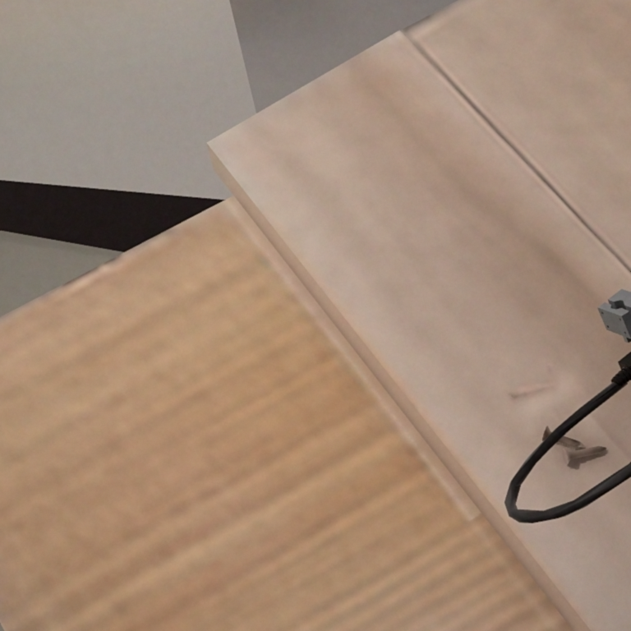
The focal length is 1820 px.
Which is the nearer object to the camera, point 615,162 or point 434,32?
point 615,162

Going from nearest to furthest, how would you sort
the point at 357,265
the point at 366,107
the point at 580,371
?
the point at 580,371, the point at 357,265, the point at 366,107

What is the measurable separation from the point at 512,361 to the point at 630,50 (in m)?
0.275

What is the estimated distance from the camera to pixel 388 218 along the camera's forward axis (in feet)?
3.904

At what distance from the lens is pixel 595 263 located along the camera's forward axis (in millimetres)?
1145

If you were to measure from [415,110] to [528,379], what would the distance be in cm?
24.0

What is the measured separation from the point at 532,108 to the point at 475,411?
0.820 ft

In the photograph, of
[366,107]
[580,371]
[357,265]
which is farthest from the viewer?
[366,107]

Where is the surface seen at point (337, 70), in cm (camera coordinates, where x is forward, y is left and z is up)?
(128.0, -1.5, 17.2)

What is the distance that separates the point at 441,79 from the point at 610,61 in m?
0.117

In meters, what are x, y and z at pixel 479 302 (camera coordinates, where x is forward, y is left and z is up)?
(1.138, -0.102, 0.008)

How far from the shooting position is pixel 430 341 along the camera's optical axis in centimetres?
112.5

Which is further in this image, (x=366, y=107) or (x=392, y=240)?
(x=366, y=107)

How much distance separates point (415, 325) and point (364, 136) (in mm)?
167

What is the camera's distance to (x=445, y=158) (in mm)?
1216

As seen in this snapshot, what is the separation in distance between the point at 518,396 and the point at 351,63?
0.311 metres

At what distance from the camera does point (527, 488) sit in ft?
3.450

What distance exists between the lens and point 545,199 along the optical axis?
1183 millimetres

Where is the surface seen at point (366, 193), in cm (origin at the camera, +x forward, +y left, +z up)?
(120.6, -3.3, 8.1)

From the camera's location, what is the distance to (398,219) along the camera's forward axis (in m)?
1.188

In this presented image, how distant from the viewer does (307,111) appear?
4.131ft

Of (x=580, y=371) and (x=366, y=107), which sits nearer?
(x=580, y=371)

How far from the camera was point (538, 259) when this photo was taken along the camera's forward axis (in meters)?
1.153
